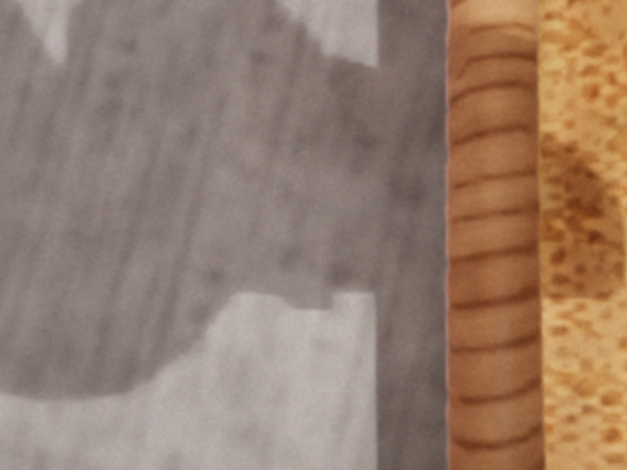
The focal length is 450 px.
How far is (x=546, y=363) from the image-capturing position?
15.5 centimetres

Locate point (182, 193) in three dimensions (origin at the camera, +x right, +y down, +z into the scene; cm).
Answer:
(-4.8, -1.9, 22.1)

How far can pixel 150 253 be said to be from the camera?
0.740ft

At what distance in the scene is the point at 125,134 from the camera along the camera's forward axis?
0.762ft

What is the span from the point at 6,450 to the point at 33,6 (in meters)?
0.19

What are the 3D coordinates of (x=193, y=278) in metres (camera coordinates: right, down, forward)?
(-0.043, 0.017, 0.218)

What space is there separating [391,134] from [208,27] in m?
0.10

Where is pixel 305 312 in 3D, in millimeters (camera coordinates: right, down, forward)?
(1, 31, 200)

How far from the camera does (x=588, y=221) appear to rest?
5.89 inches

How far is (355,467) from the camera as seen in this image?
190 millimetres

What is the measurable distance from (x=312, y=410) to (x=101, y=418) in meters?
0.09

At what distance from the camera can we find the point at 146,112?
229mm

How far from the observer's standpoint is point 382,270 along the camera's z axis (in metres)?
0.19

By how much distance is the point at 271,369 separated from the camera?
0.670ft

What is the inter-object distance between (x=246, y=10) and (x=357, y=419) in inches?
7.12

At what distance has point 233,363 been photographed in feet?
0.69
